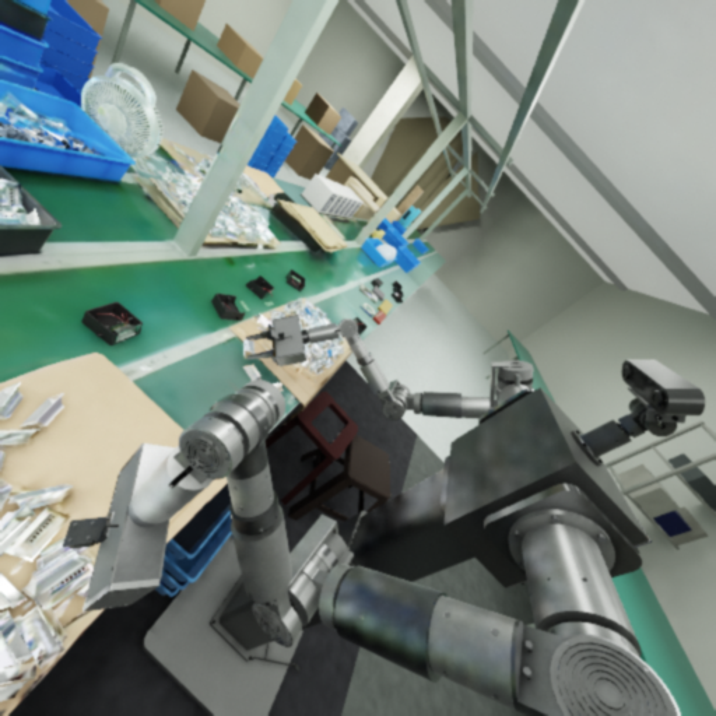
The camera sees the slotted rectangular casing seen at <56, 597> at a depth of 16.5 in.
The camera sees the brown stool seen at <367, 470> at a depth of 61.5 in.
Of the black case seen at <109, 333> and the point at <202, 705>, the more remote from the camera is the point at <202, 705>.
The point at <565, 656> appears at a camera distance of 12.2 in.
